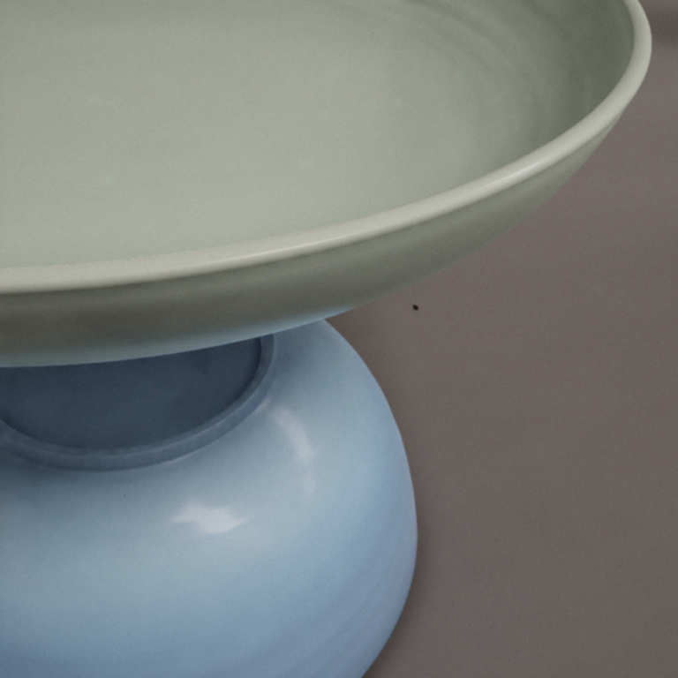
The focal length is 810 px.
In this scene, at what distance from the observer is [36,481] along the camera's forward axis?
14.7cm

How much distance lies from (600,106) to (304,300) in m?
0.05

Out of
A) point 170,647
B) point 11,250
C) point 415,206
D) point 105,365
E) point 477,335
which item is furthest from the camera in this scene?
point 477,335

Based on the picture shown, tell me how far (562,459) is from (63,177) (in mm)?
156

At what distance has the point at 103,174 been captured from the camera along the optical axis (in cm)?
14.1

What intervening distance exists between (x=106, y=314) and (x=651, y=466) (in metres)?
0.19

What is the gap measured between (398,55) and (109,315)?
0.420 feet

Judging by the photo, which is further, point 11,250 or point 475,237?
point 11,250

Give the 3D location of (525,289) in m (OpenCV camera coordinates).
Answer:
(0.068, -0.018, 0.294)

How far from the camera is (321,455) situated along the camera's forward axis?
0.534 feet

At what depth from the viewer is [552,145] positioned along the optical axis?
102mm

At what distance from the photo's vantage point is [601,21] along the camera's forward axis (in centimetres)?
15.6

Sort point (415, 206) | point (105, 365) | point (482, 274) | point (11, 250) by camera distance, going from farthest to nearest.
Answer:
point (482, 274) > point (105, 365) > point (11, 250) > point (415, 206)

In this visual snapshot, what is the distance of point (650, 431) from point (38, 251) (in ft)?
0.61

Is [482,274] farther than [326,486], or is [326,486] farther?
[482,274]

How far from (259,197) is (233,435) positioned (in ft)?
0.16

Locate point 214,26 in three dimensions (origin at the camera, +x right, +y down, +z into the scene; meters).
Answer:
(-0.031, -0.077, 0.199)

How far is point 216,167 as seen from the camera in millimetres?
144

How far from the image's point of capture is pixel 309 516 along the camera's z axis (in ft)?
0.51

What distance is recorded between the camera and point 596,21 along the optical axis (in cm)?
15.8

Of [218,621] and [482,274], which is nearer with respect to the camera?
[218,621]

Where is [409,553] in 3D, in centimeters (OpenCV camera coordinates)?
(1.6, 5.0, 18.9)

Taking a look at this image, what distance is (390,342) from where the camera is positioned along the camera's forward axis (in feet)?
0.88
